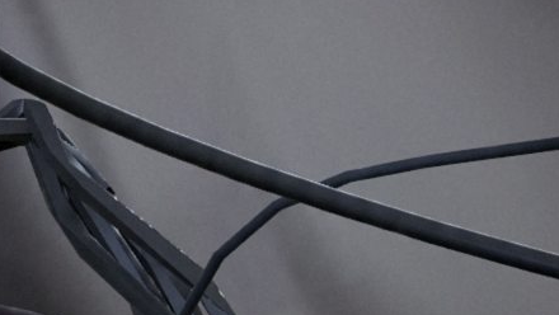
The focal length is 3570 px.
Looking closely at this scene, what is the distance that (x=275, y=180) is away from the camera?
1.802 feet

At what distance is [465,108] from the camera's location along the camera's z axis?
1.349 metres

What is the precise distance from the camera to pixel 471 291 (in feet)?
4.337

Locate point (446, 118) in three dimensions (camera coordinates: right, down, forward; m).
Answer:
(0.063, -0.015, 1.347)

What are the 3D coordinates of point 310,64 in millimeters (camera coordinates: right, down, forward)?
(12, -35, 1355)

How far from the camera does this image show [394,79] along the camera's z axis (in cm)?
135.3

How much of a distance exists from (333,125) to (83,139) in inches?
3.72

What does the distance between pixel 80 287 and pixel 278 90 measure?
0.354ft

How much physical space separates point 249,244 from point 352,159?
0.169ft

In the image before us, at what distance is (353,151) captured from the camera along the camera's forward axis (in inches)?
52.82

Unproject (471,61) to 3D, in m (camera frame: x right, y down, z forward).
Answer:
(0.073, -0.036, 1.356)

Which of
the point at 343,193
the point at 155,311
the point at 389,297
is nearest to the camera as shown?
the point at 343,193

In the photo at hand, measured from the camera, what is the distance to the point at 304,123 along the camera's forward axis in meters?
1.346

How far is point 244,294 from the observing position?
1.321 meters

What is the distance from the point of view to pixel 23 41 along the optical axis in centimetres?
135.7

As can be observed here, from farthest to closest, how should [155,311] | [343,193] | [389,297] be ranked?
[389,297] > [155,311] > [343,193]

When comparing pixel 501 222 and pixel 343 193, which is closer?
pixel 343 193

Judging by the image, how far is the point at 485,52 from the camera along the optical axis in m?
1.357

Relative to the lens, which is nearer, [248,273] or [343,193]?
[343,193]

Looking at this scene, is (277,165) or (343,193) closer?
(343,193)

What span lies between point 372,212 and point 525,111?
0.801 metres

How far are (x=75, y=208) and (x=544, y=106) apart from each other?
12.01 inches

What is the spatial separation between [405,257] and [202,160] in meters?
0.783
